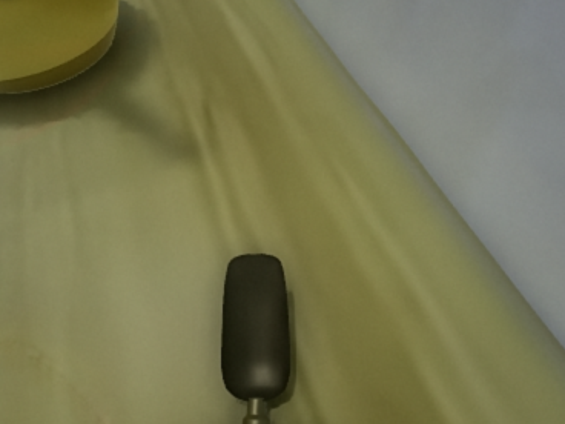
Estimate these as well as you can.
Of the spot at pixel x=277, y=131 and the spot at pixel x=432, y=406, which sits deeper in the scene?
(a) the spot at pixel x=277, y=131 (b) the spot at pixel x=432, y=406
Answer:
a
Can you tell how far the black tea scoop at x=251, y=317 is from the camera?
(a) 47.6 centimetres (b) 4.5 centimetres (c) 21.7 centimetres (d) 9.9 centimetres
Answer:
d
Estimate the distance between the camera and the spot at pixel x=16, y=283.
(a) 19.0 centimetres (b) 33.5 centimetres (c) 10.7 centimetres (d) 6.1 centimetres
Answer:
c
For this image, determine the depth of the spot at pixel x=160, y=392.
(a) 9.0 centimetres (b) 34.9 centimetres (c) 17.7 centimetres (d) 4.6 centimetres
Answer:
a
